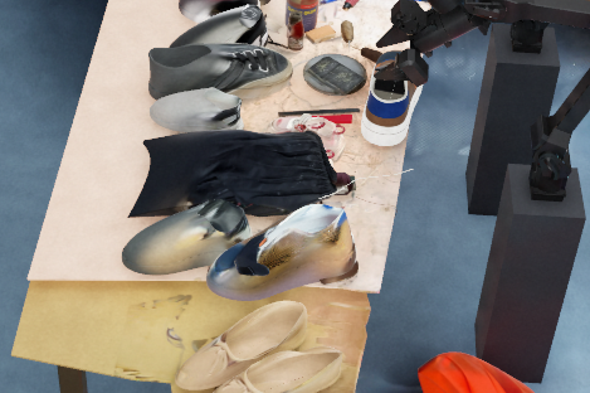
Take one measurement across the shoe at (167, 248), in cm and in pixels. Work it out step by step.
Physical size ≈ 23.6 cm
Opposite edges: (124, 266), (247, 217)
Size in pixels = √((247 - 124)² + (266 - 217)²) = 132 px
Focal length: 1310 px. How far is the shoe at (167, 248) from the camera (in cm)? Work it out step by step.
Depth = focal length × physical size / size in pixels = 1310 × 23.6 / 132 = 234.2 cm
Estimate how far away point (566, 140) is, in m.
2.46
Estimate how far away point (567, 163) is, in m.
2.50
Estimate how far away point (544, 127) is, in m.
2.46
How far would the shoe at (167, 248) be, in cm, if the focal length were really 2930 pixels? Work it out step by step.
Depth = focal length × physical size / size in pixels = 2930 × 23.6 / 132 = 523.8 cm
